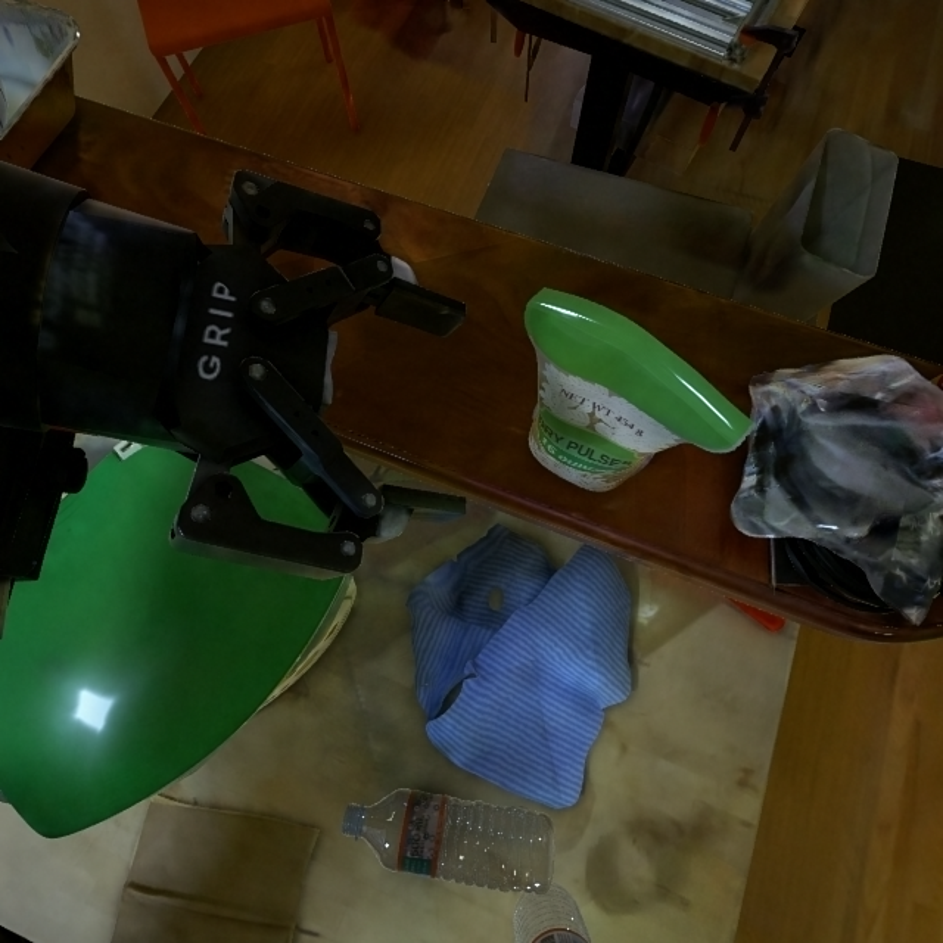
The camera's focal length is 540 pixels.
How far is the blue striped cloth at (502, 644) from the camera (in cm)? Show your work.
Actual size ≈ 24.3 cm
Edges: (408, 598), (620, 702)
Size in pixels = √((620 − 408)² + (702 − 598)²) = 236 px
Depth = focal length × actual size ÷ size in pixels = 540 × 24.3 ÷ 236 = 55.6 cm
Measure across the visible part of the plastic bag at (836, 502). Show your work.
Actual size ≈ 20.3 cm
Edges: (836, 361), (836, 602)
Size in pixels = 602 − 361 = 241 px
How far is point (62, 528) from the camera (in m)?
0.394
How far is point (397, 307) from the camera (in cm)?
23.8
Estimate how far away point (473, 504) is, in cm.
62.9
